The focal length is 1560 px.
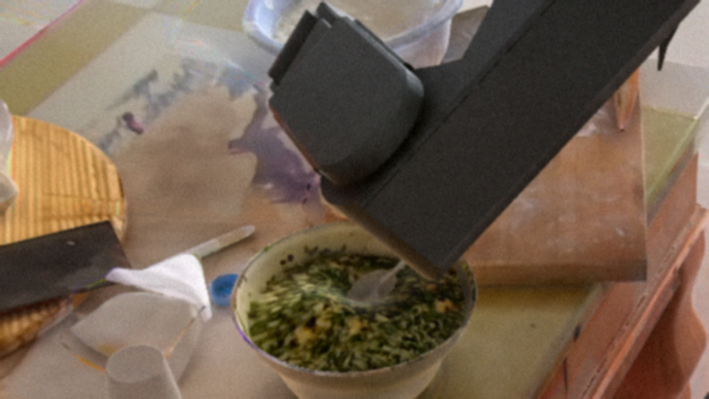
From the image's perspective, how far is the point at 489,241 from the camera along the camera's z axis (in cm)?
143.5

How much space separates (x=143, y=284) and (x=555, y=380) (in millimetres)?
381

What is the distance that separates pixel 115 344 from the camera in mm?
1374

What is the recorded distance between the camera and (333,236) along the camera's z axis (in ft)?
4.518

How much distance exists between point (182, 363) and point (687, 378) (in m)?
0.752

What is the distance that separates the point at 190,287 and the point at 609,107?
49.2 cm

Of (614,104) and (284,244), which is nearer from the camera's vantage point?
(284,244)

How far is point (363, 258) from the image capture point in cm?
137.4

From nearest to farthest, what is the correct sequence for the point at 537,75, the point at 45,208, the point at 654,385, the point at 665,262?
the point at 537,75 → the point at 45,208 → the point at 665,262 → the point at 654,385

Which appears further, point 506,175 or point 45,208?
point 45,208

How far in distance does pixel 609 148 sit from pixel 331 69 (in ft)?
2.015

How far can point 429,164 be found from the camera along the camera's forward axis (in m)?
0.898

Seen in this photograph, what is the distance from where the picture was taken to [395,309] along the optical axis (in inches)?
50.86

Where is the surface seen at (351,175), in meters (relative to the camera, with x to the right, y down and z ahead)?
(-0.002, -0.014, 0.907)

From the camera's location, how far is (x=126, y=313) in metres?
1.386

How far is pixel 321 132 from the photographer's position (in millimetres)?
946

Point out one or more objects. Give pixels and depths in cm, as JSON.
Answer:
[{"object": "paper tissue", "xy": [151, 326], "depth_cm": 136.9}]

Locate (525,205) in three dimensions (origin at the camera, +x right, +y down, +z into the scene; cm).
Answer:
(16.2, 0.6, 147.7)
